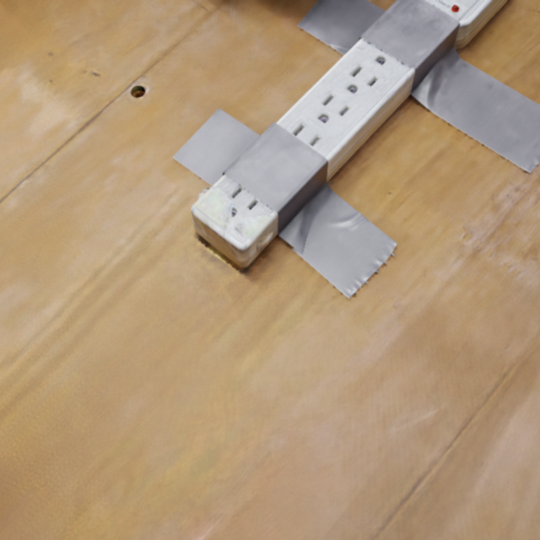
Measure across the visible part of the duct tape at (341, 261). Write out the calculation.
Physical size ≈ 14.9 cm
Edges: (205, 122), (382, 264)
Size in pixels = √((382 - 205)² + (264 - 122)²) = 227 px
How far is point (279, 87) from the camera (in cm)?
58.8
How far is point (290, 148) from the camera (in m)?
0.533
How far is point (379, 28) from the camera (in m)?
0.569
